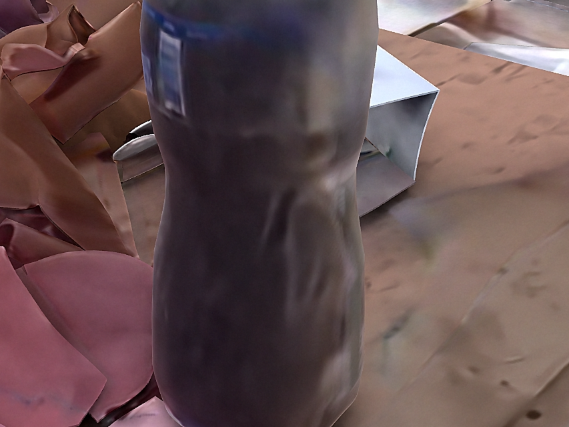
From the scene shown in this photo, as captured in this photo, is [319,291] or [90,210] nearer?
[319,291]

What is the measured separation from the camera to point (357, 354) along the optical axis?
0.459 metres

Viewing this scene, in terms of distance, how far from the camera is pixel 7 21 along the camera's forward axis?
739 mm

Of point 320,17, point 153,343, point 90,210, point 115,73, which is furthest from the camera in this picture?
point 115,73

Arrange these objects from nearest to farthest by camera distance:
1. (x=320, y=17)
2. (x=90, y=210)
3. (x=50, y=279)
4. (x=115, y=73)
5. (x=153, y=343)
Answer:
1. (x=320, y=17)
2. (x=153, y=343)
3. (x=50, y=279)
4. (x=90, y=210)
5. (x=115, y=73)

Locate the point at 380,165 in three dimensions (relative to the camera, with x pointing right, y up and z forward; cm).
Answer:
(5.3, 2.7, 66.0)

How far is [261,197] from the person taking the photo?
0.404m

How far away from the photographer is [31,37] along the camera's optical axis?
674 mm

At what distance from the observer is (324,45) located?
372mm

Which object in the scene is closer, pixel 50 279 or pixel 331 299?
pixel 331 299

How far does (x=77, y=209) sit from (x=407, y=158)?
19.6cm

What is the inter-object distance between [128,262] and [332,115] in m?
0.166

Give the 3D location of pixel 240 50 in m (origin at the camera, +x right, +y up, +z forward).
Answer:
(-0.014, 0.051, 0.368)

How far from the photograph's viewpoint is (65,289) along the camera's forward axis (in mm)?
503

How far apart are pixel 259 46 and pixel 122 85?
0.303m

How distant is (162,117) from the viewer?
1.312 feet

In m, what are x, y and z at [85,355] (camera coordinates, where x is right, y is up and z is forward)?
(-0.083, -0.059, 0.496)

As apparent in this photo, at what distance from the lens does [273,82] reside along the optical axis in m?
0.373

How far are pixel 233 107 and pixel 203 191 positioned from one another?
0.132ft

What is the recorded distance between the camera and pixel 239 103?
37.8 cm

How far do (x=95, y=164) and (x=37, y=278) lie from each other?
0.487 ft

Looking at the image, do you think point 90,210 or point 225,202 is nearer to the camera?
point 225,202

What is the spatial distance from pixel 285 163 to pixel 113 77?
11.19 inches
